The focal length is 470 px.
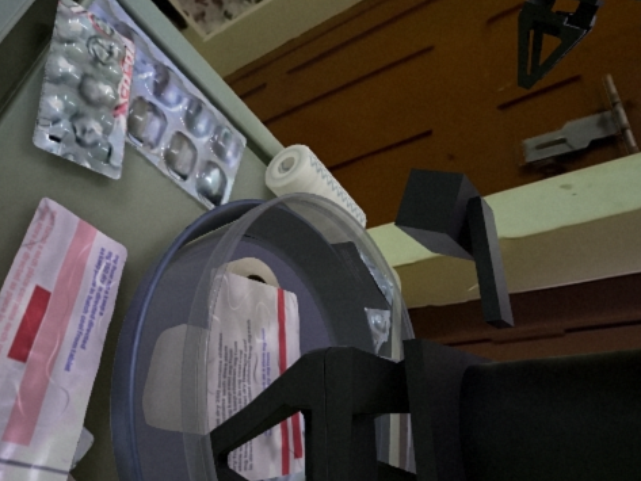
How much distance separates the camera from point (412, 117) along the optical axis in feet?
2.998

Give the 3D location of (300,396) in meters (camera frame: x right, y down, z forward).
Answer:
(-0.006, 0.047, 0.143)

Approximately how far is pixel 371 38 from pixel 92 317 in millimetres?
1146

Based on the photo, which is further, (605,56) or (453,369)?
(605,56)

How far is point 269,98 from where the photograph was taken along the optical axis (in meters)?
1.311

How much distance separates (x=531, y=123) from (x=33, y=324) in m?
0.753

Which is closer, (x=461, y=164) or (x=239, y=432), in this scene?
(x=239, y=432)

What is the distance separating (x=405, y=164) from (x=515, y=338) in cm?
39.0

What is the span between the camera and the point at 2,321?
0.491 ft

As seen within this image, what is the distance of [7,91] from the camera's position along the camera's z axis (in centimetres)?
19.4

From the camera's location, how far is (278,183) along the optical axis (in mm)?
301

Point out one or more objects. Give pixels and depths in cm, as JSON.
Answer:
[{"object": "large silver blister strip", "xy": [156, 95], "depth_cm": 24.6}, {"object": "small silver pill strip", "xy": [105, 60], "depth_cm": 21.5}]

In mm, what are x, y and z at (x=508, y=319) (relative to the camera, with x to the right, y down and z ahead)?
(70, 29, 175)

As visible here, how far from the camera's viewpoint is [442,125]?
0.854 meters

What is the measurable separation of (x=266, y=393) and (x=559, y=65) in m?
0.814

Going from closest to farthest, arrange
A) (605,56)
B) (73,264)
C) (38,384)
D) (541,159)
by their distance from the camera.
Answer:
(38,384), (73,264), (541,159), (605,56)

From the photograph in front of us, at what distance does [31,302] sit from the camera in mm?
160

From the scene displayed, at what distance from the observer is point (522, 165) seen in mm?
706
